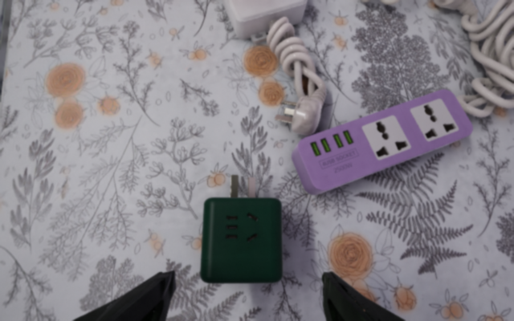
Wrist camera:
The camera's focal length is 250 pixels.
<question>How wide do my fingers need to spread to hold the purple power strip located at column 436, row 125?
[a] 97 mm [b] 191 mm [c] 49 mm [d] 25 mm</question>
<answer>c</answer>
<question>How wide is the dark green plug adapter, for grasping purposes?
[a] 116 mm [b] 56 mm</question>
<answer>b</answer>
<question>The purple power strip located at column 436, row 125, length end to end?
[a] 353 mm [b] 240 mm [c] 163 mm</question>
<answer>c</answer>
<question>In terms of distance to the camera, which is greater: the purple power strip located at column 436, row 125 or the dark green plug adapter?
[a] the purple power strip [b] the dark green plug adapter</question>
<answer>a</answer>
